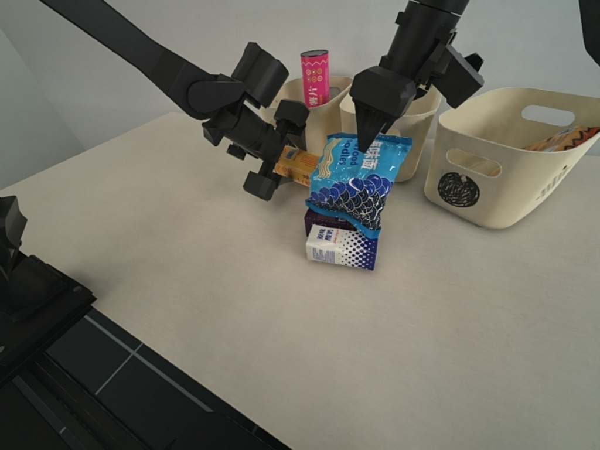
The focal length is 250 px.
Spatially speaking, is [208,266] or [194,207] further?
[194,207]

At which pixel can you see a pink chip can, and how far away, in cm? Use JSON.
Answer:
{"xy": [320, 81], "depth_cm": 59.8}

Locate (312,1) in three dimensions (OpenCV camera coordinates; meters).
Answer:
(0.031, -0.547, 0.607)

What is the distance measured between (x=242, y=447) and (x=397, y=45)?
930 mm

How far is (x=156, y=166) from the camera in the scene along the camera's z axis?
0.711 m

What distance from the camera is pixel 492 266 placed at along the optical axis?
1.185 ft

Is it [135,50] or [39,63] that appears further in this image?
[39,63]

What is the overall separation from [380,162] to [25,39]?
78.27 inches

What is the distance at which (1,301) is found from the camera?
0.319m

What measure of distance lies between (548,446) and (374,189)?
31.1 centimetres

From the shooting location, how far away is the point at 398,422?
0.246 meters

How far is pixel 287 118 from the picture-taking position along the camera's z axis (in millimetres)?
441

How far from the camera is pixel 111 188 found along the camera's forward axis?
647mm

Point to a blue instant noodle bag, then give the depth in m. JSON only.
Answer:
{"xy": [365, 177], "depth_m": 0.375}

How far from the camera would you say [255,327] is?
33.2 centimetres

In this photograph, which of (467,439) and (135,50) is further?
(135,50)

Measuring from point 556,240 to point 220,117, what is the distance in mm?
539

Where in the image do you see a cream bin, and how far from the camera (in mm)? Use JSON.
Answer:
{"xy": [481, 133], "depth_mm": 523}

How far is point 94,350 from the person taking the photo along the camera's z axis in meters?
1.112

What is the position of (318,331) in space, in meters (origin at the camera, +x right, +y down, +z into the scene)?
(0.024, 0.137, 0.319)
